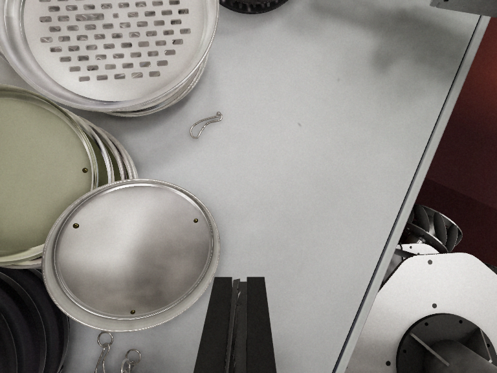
**With a tolerance of 0.02 meters, is the gripper pointed at the spot at pixel (208, 189)?**
No

**teleop check: sideways distance from claw to the round slotted metal plate at pixel (39, 58)?**
0.144 meters left

**What's the distance between the gripper's fingertips and the spot at pixel (417, 21)?**
0.359 meters

**Could you work out how far sideways the hand has to go to line up with the spot at pixel (329, 256)?**
0.089 meters right

**if the hand moves 0.07 meters straight ahead, does it still fall short of the round slotted metal plate at pixel (39, 58)**
Yes

**fingertips to the spot at pixel (329, 256), forward component along the gripper's pointing direction only?**
0.151 meters

**Given the gripper's current pointing direction, how far ahead of the fingertips is the spot at pixel (208, 189)?**
0.181 meters

